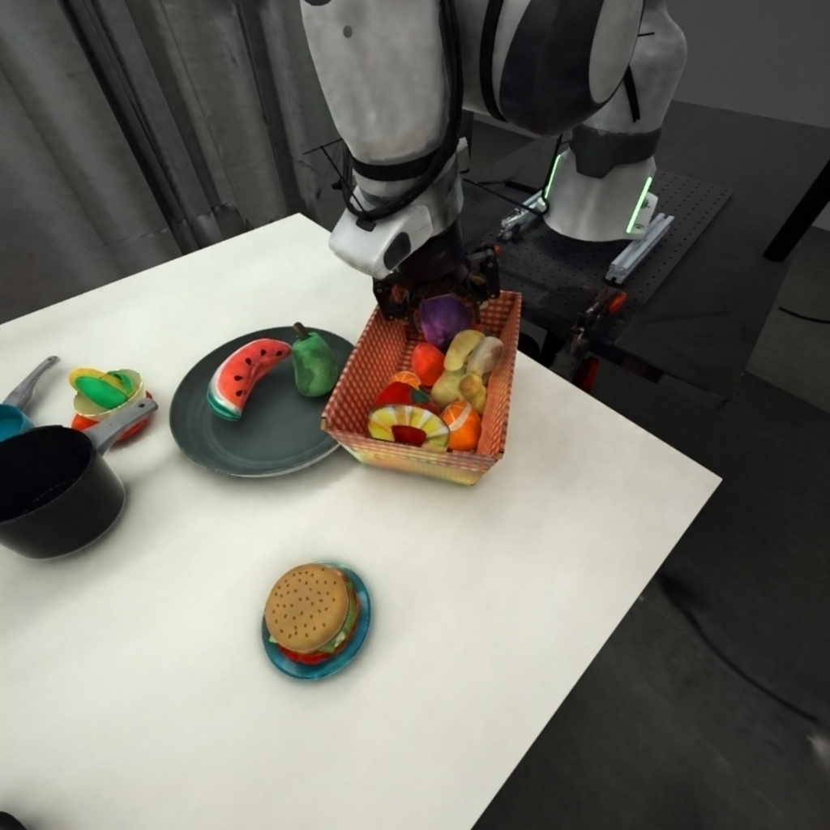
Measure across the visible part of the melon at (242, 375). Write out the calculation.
Actual span ≈ 12.1 cm
Opposite edges: (214, 412), (272, 339)
Span in pixels = √((272 - 214)² + (412 - 339)²) = 93 px
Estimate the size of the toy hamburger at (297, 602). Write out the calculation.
Actual span ≈ 6.6 cm
Opposite edges: (271, 589), (341, 624)
Span in pixels = √((341 - 271)² + (624 - 589)²) = 78 px
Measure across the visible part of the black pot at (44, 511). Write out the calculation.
Actual span ≈ 12.2 cm
Opposite edges: (66, 427), (96, 539)
Span in pixels = √((96 - 66)² + (539 - 427)²) = 116 px
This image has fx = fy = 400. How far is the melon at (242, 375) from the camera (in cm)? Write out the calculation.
Distance from the camera = focal length × actual span / span in pixels = 400 × 12.1 / 93 = 52.0 cm
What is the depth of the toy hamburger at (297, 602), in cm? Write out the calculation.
Distance from the camera = focal length × actual span / span in pixels = 400 × 6.6 / 78 = 33.8 cm
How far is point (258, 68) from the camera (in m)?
1.14
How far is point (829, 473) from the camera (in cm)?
131.8
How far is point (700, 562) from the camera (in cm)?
114.9
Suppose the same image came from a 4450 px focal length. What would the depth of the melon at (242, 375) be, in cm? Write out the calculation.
Distance from the camera = focal length × actual span / span in pixels = 4450 × 12.1 / 93 = 579.0 cm
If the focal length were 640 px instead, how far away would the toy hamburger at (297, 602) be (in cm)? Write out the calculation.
Distance from the camera = focal length × actual span / span in pixels = 640 × 6.6 / 78 = 54.2 cm
